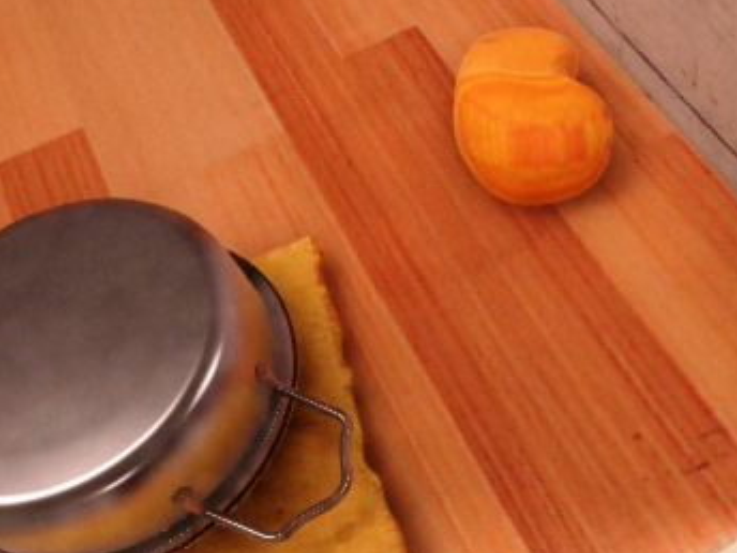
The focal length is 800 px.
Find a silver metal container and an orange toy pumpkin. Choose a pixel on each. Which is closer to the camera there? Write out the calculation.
Silver metal container: pixel (144, 446), depth ≈ 17.2 cm
Orange toy pumpkin: pixel (532, 88), depth ≈ 23.6 cm
Depths: 17.2 < 23.6
Answer: silver metal container
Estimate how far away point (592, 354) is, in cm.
22.2
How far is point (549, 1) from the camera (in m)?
0.291
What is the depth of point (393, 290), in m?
0.236
